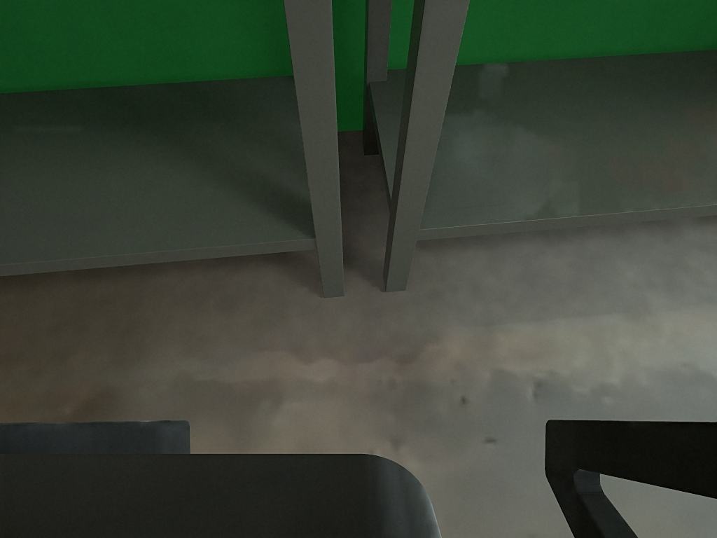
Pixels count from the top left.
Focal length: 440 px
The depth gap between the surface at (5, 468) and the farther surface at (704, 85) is twenty-nine inches.
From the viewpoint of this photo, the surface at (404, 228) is twenty-four inches away.
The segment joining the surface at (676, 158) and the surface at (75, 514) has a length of thirty-four inches.
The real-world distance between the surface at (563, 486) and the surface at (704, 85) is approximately thirty-seven inches.
